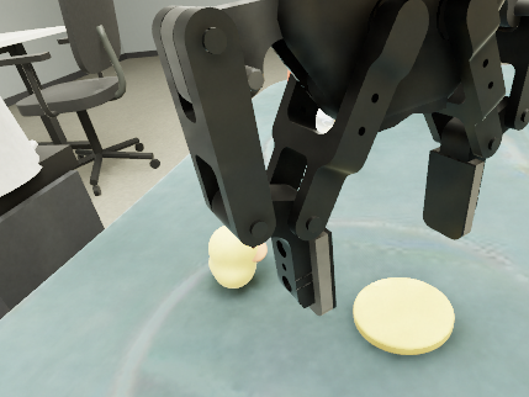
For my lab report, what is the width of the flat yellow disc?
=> 4.7 cm
